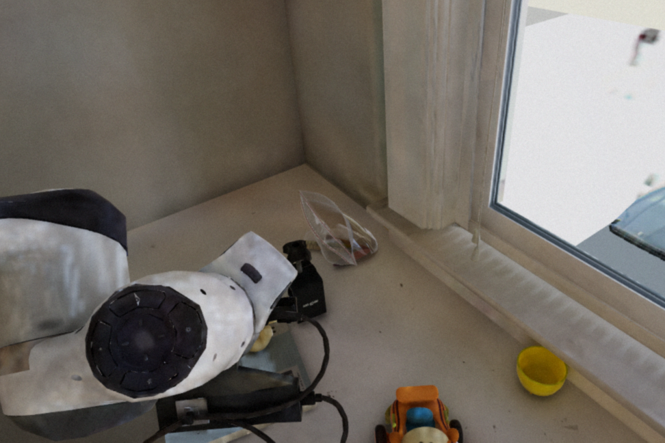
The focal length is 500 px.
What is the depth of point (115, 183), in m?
0.92
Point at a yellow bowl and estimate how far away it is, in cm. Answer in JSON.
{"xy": [547, 379], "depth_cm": 63.4}
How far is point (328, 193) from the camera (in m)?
1.03
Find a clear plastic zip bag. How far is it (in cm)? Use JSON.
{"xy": [317, 219], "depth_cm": 79.0}
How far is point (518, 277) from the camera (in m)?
0.69
